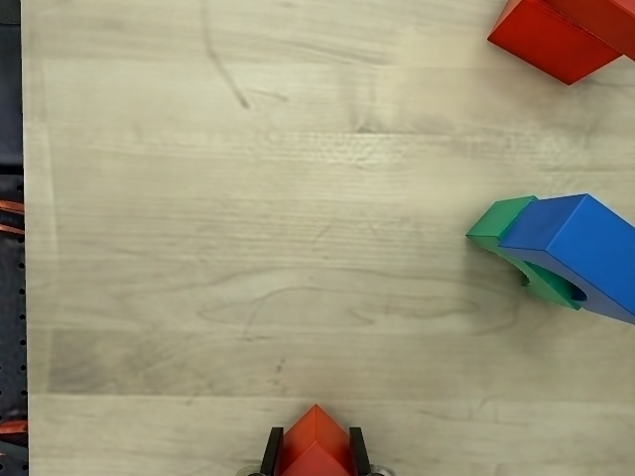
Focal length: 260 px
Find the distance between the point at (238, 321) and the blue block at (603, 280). The distance is about 18.1 cm.
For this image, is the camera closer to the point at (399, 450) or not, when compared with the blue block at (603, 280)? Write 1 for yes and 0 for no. 0
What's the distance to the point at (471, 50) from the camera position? Depth: 16.2 cm.
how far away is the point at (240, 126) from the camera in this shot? That's 16.3 cm.
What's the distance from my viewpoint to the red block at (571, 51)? Estimated at 14.3 cm.
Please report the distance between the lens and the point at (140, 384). About 16.8 cm from the camera.
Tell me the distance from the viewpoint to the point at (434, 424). 17.0 cm.
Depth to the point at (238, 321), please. About 16.7 cm from the camera.
